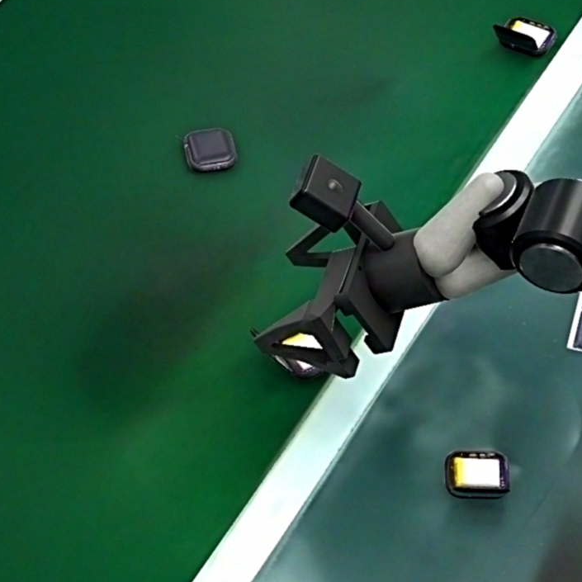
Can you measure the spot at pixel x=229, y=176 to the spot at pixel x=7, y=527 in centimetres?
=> Around 41 centimeters.
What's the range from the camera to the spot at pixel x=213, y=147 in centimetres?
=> Estimated at 171 centimeters.
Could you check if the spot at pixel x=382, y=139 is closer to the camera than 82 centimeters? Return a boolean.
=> false
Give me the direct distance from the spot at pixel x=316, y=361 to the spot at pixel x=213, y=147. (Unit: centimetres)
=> Best guess: 34 centimeters.
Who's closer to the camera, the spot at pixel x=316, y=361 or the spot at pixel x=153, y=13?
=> the spot at pixel x=316, y=361
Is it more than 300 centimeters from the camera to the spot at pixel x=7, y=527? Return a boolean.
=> false
